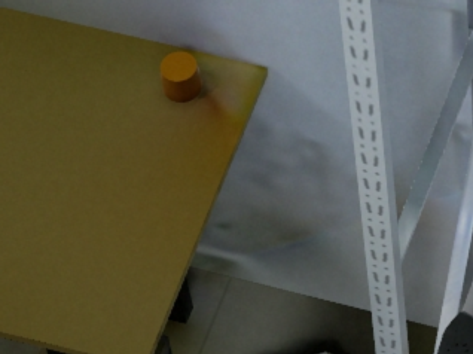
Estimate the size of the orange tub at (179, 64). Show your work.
Real size ≈ 8.1 cm
Edges: (181, 52), (181, 102)
Size in pixels = 102 - 52 = 50 px
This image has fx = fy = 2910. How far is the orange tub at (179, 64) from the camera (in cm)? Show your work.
Depth = focal length · real size / size in pixels = 2910 · 8.1 / 50 = 471.4 cm
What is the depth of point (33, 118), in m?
4.679
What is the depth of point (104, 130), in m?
4.662
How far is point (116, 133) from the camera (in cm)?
465.8
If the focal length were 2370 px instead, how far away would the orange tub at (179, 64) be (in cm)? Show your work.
Depth = focal length · real size / size in pixels = 2370 · 8.1 / 50 = 383.9 cm
